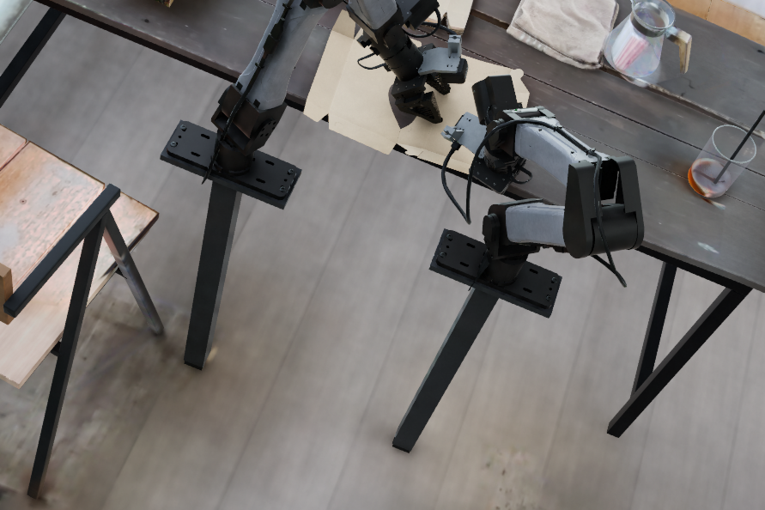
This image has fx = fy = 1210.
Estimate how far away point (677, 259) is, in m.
2.132
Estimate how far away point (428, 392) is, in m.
2.292
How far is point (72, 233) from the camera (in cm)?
174.9
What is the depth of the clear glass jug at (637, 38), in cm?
232.0
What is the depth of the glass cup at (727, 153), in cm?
209.0
